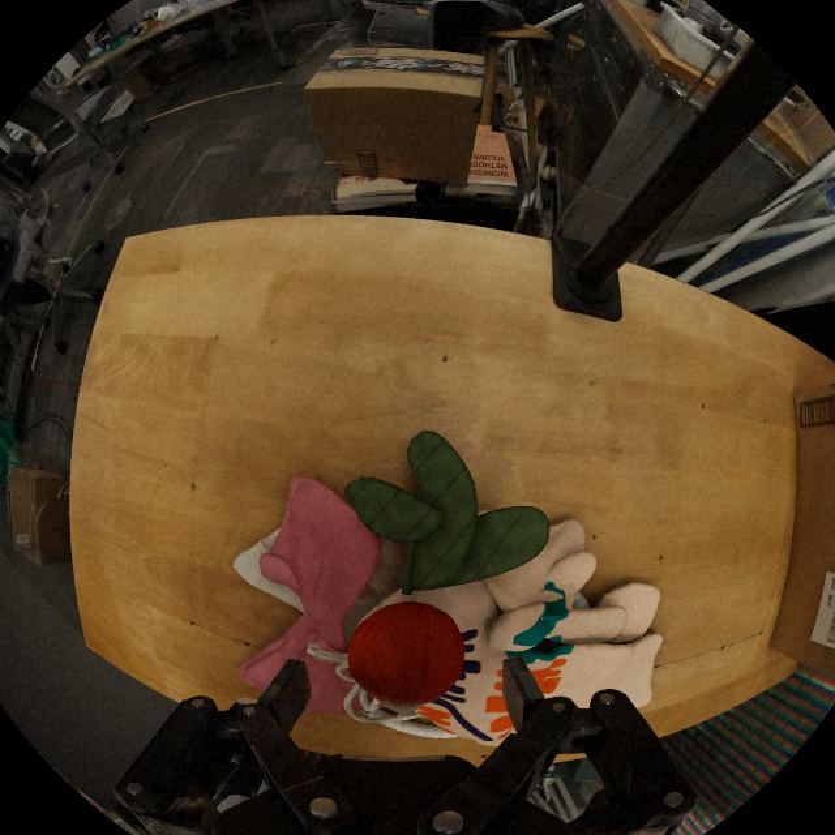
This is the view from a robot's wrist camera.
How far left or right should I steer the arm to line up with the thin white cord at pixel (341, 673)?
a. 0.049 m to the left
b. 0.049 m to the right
a. 0.049 m to the left
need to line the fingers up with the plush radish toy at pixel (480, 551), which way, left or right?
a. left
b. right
b. right
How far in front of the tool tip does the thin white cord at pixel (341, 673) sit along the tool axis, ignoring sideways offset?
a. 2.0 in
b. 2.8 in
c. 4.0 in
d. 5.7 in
b. 2.8 in
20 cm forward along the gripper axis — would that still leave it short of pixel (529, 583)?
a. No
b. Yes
a. No
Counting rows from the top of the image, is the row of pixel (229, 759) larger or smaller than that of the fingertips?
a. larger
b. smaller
a. larger
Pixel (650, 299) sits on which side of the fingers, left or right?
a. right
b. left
a. right
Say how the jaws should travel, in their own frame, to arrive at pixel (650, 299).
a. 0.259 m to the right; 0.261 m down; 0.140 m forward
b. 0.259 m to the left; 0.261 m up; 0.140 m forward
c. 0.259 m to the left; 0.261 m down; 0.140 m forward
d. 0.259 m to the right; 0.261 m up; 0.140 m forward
d. 0.259 m to the right; 0.261 m up; 0.140 m forward
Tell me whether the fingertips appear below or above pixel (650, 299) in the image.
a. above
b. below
b. below
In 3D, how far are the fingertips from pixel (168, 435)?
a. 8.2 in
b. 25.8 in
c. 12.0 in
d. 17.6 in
c. 12.0 in
